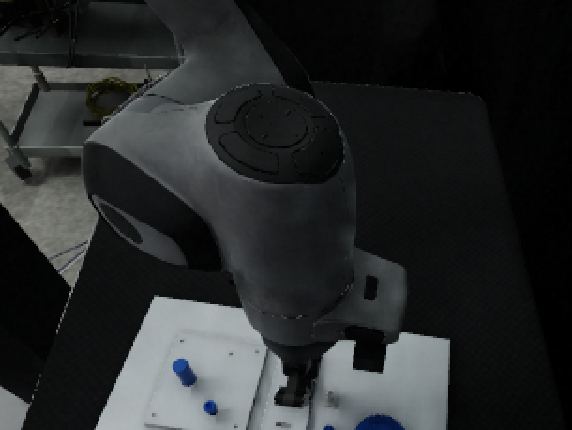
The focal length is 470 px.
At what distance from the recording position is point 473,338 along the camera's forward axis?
22.55 inches

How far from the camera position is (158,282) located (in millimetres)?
668

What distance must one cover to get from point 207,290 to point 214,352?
0.10m

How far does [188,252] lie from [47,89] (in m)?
1.97

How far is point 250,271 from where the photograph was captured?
0.29m

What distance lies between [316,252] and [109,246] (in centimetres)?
50.1

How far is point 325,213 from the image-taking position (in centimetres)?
25.8

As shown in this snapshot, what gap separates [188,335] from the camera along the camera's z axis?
1.958 feet

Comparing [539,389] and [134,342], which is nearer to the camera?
[539,389]

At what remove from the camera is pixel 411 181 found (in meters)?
0.76

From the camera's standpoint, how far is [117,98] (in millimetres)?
2029

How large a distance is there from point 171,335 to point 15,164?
1.48 metres

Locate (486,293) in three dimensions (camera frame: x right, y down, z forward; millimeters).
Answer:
(283, 112, 614)

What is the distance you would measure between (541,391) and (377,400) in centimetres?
20.7

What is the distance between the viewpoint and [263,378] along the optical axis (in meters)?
0.56

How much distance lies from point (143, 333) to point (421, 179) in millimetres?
468

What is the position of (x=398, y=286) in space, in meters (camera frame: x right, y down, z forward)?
(0.091, 0.058, 0.360)

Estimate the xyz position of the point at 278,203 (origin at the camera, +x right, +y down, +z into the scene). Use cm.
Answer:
(-0.1, -0.4, 24.6)

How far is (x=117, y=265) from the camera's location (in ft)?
2.26
